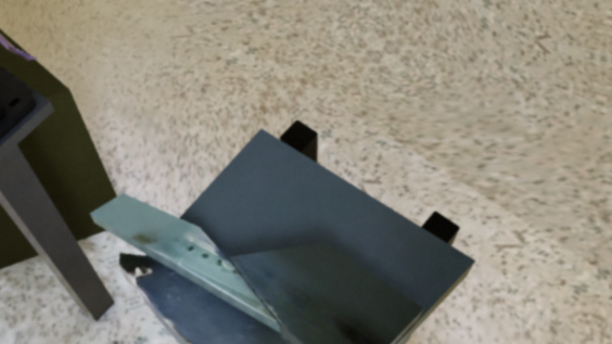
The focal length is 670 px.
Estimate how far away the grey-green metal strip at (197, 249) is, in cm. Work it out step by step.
Physical span ≈ 4.3 cm
Opposite edges: (183, 275), (206, 235)
Span in pixels = √((206 - 183)² + (275 - 235)²) = 46 px
Depth = focal length · physical span / span in pixels = 670 · 4.3 / 46 = 62.6 cm
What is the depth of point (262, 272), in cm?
60.1
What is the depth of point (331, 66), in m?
1.237
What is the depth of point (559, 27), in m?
1.227
